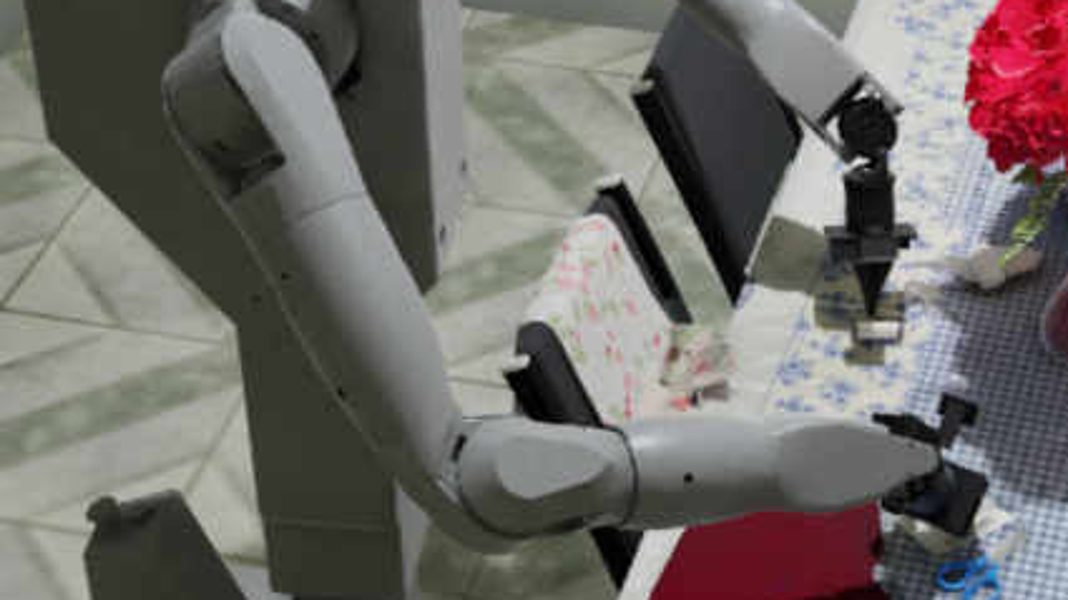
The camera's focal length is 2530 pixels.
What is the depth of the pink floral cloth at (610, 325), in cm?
287.6
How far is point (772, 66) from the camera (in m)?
2.875
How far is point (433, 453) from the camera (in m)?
2.214
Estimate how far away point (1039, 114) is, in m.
2.613
